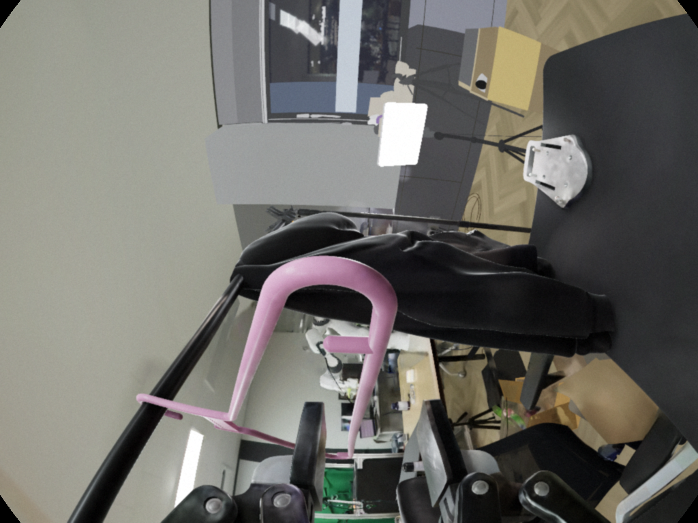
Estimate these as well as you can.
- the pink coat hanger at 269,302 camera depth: 7.2 centimetres
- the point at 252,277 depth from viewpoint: 47.1 centimetres
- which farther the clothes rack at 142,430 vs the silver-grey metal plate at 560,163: the silver-grey metal plate
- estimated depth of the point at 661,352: 27.9 centimetres
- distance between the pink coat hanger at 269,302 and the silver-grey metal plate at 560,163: 80.1 centimetres
